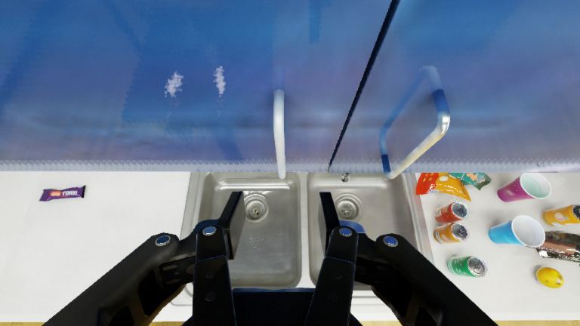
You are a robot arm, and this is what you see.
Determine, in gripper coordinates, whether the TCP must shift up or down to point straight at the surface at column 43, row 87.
up
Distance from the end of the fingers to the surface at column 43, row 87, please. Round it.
17 cm
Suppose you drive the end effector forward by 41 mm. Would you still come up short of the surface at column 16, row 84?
no
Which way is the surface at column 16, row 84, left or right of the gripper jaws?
left
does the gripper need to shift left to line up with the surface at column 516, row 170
no
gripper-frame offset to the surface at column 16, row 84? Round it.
left 17 cm, up 7 cm, forward 3 cm
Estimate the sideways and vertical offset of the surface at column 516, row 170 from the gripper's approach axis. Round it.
right 28 cm, down 4 cm
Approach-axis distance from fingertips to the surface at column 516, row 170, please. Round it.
14 cm
